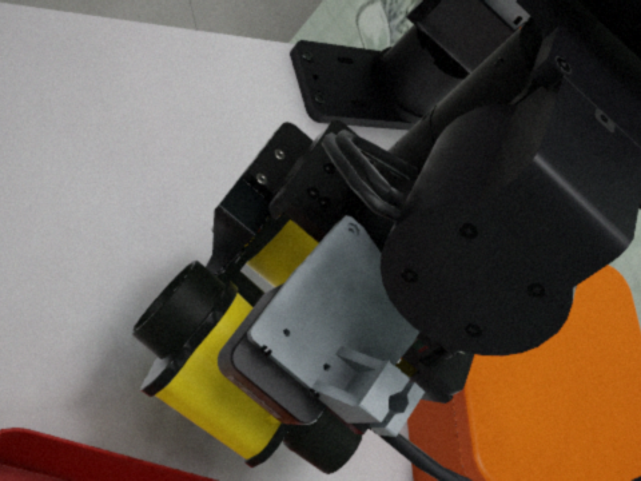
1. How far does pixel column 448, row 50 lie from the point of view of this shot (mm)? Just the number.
627
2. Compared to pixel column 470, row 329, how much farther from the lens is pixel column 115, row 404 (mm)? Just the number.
216
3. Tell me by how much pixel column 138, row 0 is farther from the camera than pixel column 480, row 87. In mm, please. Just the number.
1322
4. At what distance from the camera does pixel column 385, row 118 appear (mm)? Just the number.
689
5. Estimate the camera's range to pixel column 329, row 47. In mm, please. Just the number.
692
